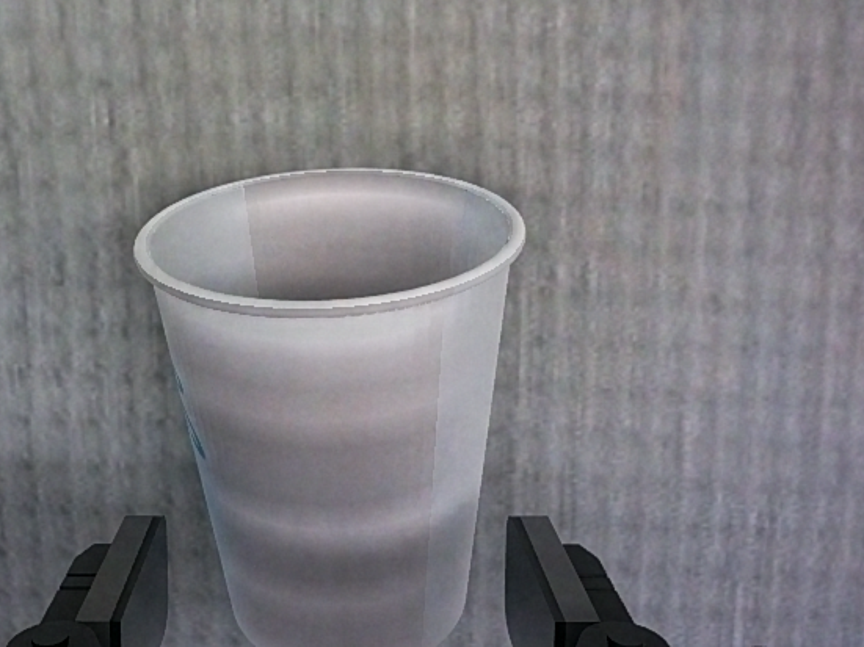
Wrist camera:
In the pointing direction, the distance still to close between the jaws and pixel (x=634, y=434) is 5.9 centimetres.
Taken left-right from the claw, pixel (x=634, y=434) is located 7.1 centimetres right.
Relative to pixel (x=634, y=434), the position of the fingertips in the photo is lower.
